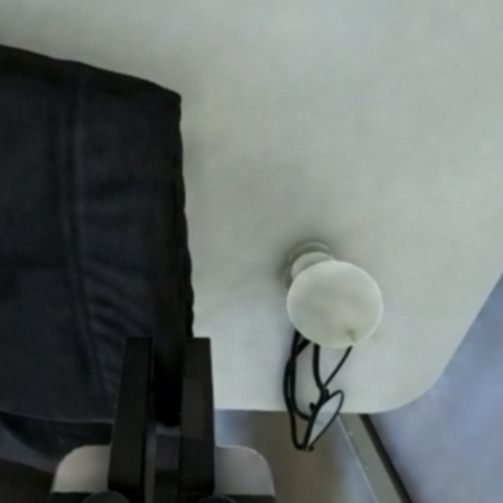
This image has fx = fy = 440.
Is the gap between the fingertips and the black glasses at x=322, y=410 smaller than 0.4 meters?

Yes

